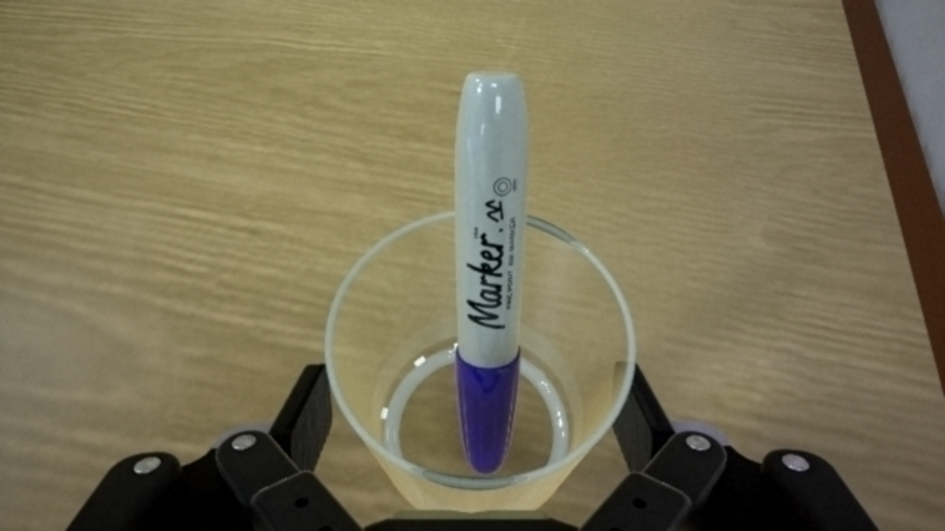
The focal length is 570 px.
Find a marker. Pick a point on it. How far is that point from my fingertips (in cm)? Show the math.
Where the fingertips would meet: pixel (471, 368), depth ≈ 18.4 cm
Marker: pixel (480, 213), depth ≈ 15.1 cm
Forward = object depth − fingertip depth = 15.1 − 18.4 = -3.3 cm
Right of the fingertips ≈ 0.2 cm
Down from the fingertips ≈ -4.7 cm
Straight-line distance = √(forward² + right² + down²) = √((-3.3)² + 0.2² + (-4.7)²) = 5.7 cm
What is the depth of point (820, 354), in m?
0.242
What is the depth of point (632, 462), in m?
0.149
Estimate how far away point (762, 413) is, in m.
0.227
